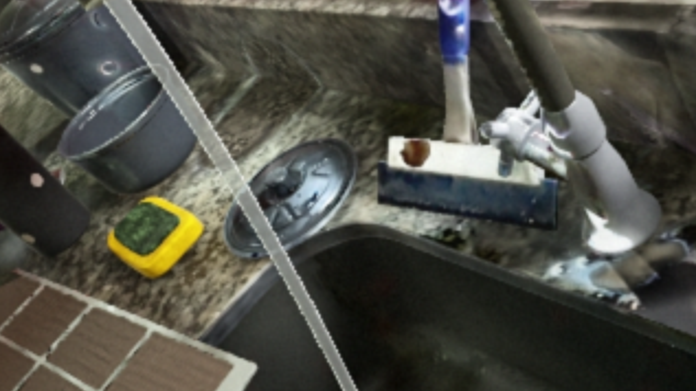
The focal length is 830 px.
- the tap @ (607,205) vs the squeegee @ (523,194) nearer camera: The tap.
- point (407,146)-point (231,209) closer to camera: Point (407,146).
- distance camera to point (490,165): 55.1 centimeters.
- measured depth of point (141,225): 77.6 centimeters.
